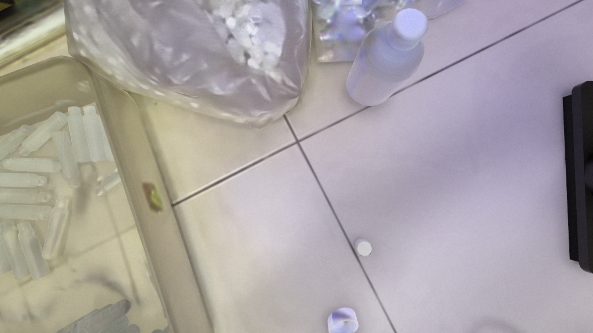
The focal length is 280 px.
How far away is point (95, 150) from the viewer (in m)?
0.323

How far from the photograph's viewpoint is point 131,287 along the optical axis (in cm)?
32.6

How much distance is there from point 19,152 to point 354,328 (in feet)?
1.395

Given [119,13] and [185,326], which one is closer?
[119,13]

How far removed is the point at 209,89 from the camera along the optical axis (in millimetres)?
219

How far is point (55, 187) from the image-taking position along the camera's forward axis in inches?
13.32

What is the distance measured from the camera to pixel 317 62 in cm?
33.0

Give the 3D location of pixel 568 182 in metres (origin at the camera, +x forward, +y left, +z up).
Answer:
(0.313, -0.299, -0.018)

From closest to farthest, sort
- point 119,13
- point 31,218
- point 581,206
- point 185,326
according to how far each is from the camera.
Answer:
point 119,13 → point 185,326 → point 581,206 → point 31,218

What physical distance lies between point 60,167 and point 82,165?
0.025 meters

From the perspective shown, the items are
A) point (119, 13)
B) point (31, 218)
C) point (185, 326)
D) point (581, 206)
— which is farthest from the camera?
point (31, 218)

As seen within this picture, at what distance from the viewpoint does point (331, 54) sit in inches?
12.89

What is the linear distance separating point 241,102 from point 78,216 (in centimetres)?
26.6

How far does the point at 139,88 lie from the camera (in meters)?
0.280

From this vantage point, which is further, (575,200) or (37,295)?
(37,295)

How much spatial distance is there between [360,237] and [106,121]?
27.8 cm

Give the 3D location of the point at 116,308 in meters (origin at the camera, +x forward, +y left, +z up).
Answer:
(0.301, 0.190, -0.150)

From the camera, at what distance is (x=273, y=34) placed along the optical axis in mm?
235

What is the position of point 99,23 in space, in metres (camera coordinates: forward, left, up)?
(0.240, 0.166, 0.120)

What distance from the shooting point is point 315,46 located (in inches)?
12.84

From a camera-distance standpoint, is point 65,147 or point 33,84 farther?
point 65,147

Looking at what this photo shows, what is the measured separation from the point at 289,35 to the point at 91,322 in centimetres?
31.7

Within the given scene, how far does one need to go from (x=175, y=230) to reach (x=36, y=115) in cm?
22.0
